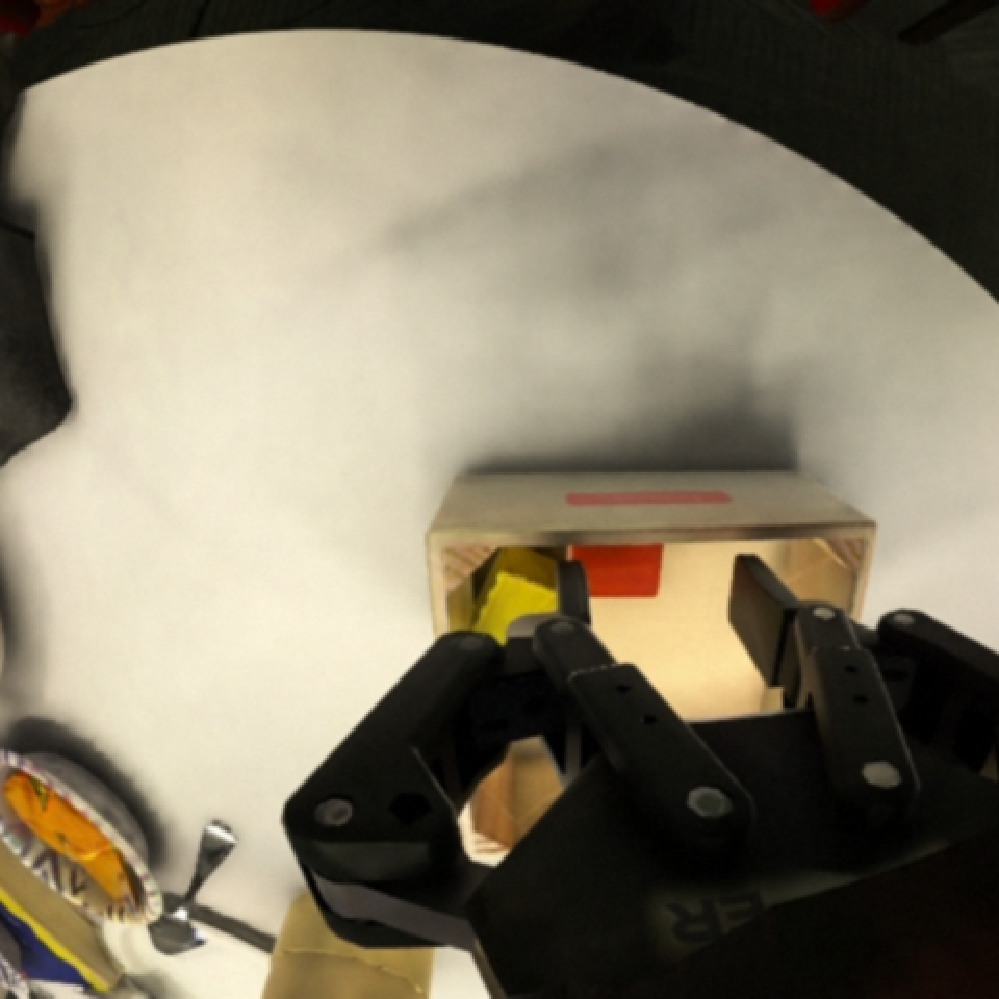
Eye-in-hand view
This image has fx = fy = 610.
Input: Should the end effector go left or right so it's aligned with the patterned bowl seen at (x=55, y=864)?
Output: left
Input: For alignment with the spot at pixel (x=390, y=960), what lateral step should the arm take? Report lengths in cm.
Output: left 11.9
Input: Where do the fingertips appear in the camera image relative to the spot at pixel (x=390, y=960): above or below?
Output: above
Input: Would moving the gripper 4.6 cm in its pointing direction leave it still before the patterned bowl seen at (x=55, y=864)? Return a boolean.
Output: false
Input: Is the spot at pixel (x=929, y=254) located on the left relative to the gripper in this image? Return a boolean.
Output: false
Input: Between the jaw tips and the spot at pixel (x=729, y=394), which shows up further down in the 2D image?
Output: the jaw tips
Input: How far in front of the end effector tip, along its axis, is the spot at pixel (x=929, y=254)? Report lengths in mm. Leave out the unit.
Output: 58
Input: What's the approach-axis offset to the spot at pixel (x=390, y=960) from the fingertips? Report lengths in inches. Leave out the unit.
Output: 0.6
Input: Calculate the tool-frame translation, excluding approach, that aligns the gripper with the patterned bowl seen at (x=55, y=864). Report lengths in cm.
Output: left 37.7, then down 23.8
